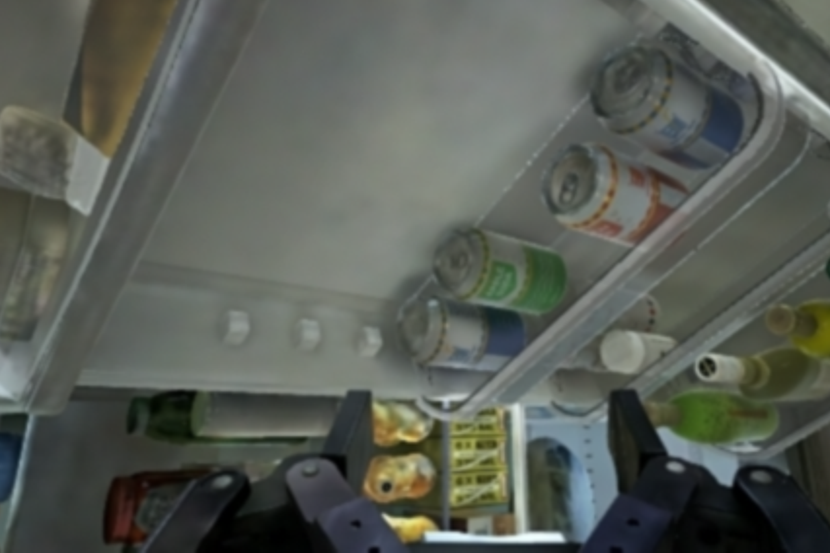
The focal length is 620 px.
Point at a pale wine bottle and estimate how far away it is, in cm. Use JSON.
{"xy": [784, 380], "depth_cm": 70.1}
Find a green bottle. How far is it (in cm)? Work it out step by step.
Location: (731, 415)
Opposite edges: (710, 389), (710, 443)
Apparent span = 443 - 389 = 54 px
Physical span ≈ 6.4 cm
Depth = focal length × physical span / apparent span = 620 × 6.4 / 54 = 73.5 cm
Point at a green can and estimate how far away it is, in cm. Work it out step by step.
Location: (503, 277)
Opposite edges: (434, 254), (564, 290)
Apparent span = √((564 - 434)² + (290 - 254)²) = 135 px
Physical span ≈ 12.7 cm
Depth = focal length × physical span / apparent span = 620 × 12.7 / 135 = 58.3 cm
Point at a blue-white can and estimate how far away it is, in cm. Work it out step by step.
Location: (704, 131)
Opposite edges: (596, 70), (739, 142)
Apparent span = √((739 - 596)² + (142 - 70)²) = 160 px
Physical span ≈ 12.5 cm
Depth = focal length × physical span / apparent span = 620 × 12.5 / 160 = 48.4 cm
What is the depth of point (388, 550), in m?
0.117
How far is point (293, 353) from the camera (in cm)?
52.5
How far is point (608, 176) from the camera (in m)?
0.431
